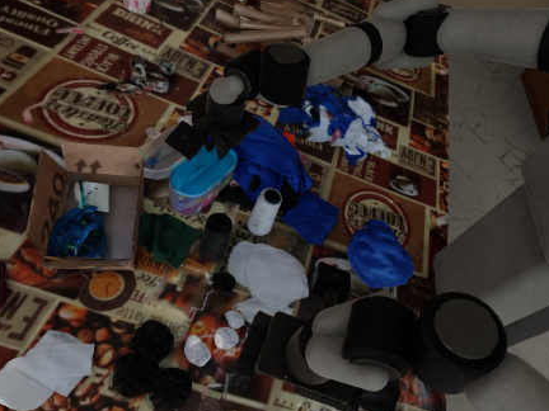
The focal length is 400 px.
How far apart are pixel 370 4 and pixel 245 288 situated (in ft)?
3.92

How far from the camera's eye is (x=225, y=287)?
690 mm

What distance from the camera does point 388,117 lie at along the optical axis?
3.560 ft

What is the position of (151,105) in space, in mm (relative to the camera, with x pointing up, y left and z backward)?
(209, 253, -887)

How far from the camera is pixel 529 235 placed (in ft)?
1.79

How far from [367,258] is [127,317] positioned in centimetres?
44.3

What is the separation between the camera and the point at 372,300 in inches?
12.82

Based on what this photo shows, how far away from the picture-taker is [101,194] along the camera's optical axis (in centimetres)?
71.4

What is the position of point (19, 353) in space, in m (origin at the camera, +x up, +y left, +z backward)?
(-0.199, 0.338, -0.578)

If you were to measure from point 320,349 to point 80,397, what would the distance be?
0.39 m

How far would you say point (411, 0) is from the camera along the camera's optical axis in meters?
0.61

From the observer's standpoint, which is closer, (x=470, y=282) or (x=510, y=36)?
(x=510, y=36)

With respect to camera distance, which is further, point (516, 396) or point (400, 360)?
point (400, 360)

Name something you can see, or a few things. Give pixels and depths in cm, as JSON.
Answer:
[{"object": "open brown cardboard box", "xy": [125, 165], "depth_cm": 71.2}, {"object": "blue cloth", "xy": [388, 268], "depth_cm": 78.8}, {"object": "white rectangle", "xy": [27, 364], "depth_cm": 56.7}]

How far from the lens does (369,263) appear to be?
0.79 meters

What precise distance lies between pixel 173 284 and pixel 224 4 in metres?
0.85

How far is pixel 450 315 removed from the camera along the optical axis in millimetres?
281

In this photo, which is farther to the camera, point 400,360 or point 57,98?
point 57,98
